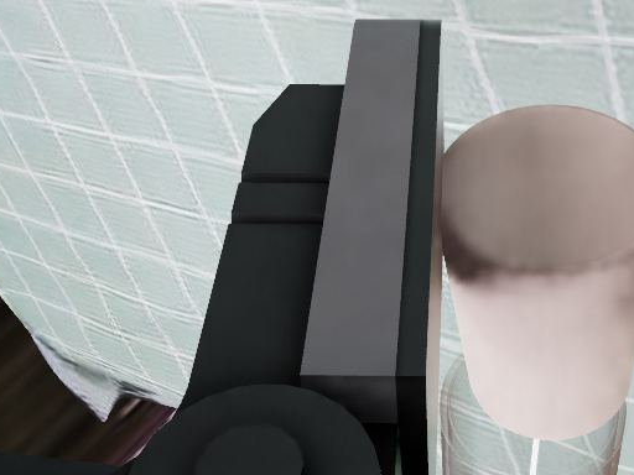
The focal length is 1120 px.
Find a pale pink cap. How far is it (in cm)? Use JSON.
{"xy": [533, 266], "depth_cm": 8.5}
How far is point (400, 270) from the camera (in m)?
0.065
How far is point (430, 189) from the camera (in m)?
0.070
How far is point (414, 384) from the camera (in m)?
0.059
